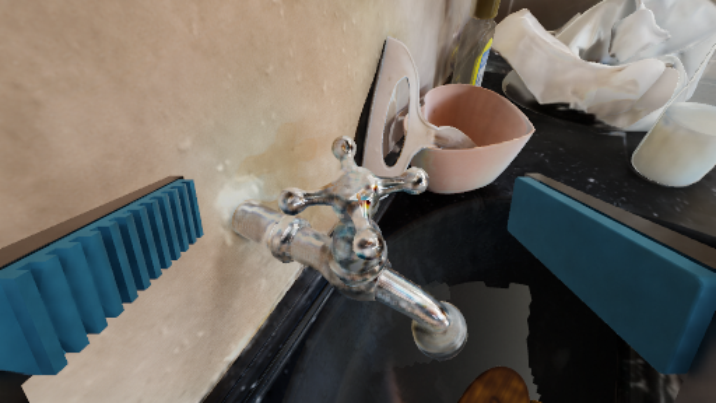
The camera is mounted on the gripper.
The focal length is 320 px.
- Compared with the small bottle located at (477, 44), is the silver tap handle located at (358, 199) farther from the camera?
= no
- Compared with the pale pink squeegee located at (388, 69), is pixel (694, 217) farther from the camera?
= yes
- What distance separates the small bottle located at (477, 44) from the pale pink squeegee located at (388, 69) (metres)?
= 0.165
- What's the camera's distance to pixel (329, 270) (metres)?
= 0.144
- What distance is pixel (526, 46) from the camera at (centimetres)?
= 38.2
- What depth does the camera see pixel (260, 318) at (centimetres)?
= 22.9
